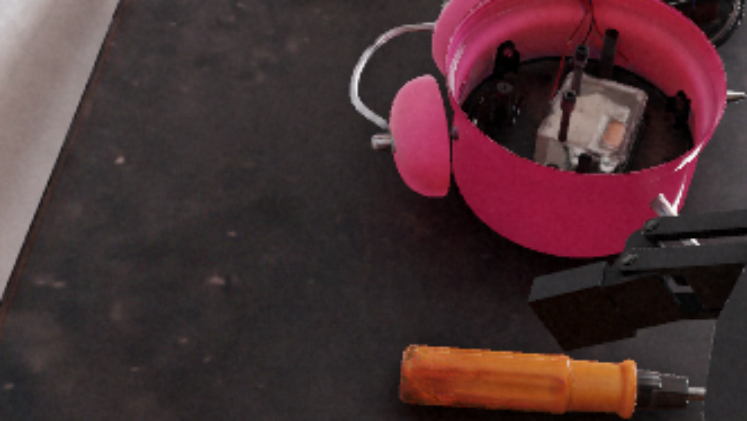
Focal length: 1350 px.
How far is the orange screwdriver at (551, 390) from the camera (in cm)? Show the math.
True size: about 2.0 cm
Edges: (550, 411), (554, 355)
Size in pixels = sqrt((554 - 550)^2 + (411 - 355)^2) = 56 px
Depth = focal length * true size / size in pixels = 1350 * 2.0 / 56 = 48.2 cm
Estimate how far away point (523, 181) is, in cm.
53.1
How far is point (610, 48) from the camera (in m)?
0.594
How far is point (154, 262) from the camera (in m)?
0.535
